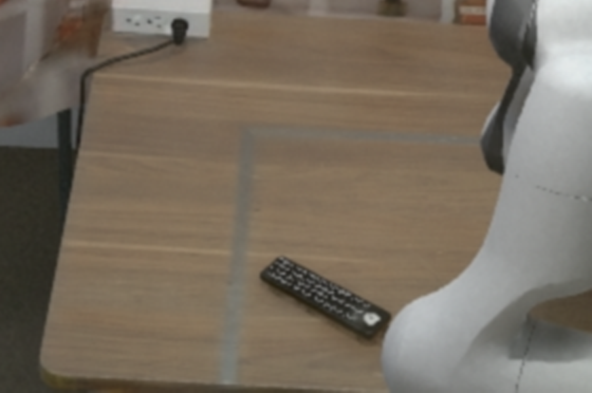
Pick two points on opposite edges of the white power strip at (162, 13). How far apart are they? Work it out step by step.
Physical size: about 13.9 cm
Opposite edges: (112, 9), (211, 17)
Apparent size = sqrt((211 - 112)^2 + (17 - 9)^2) = 99 px
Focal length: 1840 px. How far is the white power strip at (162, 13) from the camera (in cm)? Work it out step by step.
Distance from the camera = focal length * physical size / apparent size = 1840 * 13.9 / 99 = 258.3 cm
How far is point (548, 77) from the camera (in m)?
1.561
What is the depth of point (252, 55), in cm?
259.5
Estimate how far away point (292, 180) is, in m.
2.382
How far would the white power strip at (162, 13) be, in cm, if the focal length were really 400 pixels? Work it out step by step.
Distance from the camera = focal length * physical size / apparent size = 400 * 13.9 / 99 = 56.2 cm
